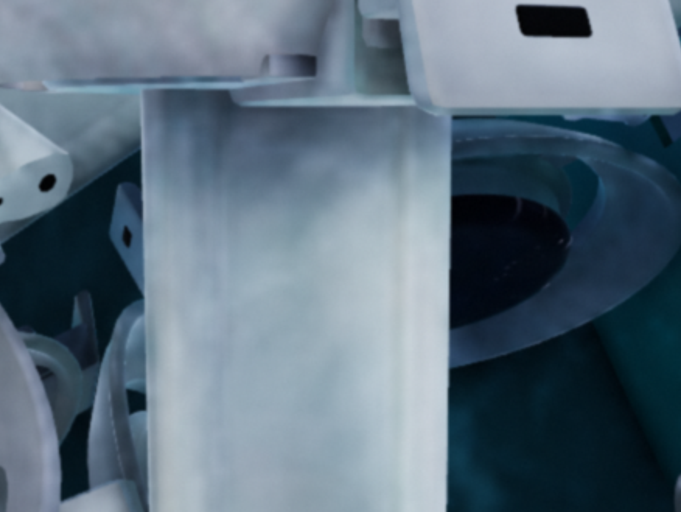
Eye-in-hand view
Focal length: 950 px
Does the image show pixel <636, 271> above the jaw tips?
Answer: yes
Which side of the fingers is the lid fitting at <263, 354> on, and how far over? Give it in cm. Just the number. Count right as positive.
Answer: -1.1
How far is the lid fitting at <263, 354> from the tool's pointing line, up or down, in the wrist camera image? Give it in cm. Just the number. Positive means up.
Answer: +0.5
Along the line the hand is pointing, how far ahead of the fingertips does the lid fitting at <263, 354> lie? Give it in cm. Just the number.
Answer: 4.2
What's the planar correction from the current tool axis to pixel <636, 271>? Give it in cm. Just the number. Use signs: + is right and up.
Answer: (+8.9, +0.2)
